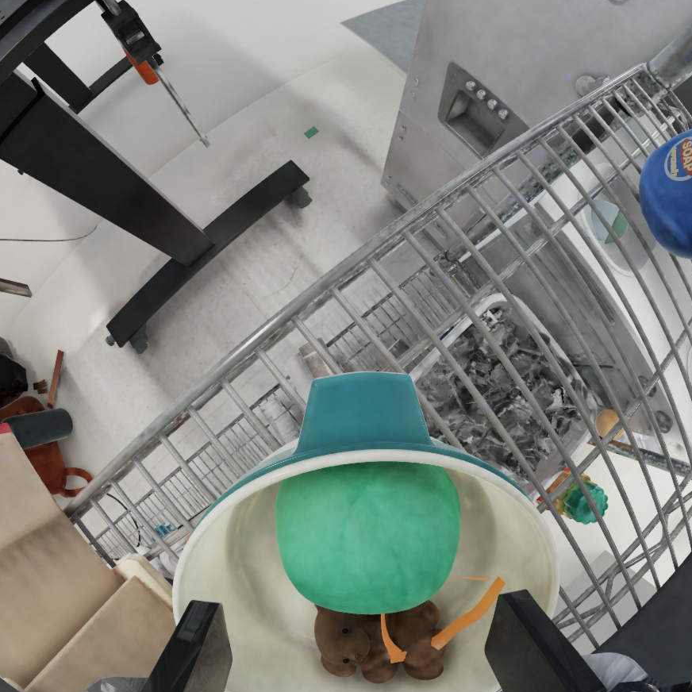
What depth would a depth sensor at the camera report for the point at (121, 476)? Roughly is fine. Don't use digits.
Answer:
Six inches
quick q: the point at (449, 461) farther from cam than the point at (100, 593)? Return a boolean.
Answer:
False
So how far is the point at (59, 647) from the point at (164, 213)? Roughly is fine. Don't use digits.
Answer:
Twenty-four inches
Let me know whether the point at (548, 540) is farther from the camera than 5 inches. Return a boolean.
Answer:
False
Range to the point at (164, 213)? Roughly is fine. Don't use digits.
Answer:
Twenty-one inches
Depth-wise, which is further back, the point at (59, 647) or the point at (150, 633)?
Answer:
The point at (150, 633)
